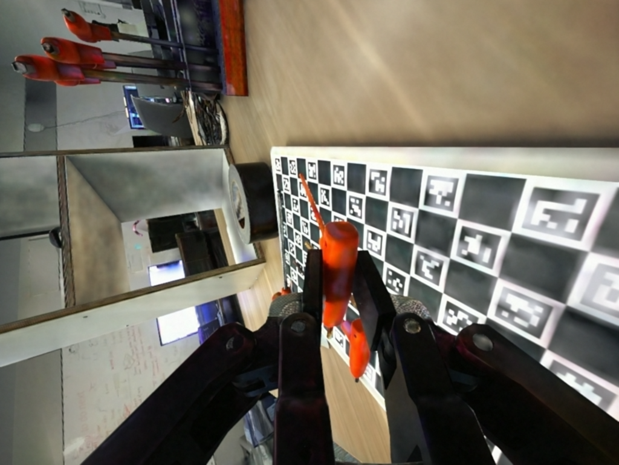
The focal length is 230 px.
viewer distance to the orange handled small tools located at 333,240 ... 0.091 m
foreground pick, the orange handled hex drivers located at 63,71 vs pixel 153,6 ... the orange handled hex drivers located at 63,71
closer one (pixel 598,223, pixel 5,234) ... pixel 598,223
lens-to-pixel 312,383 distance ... 0.057 m
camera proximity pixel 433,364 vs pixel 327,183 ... pixel 433,364
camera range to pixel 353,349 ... 0.184 m
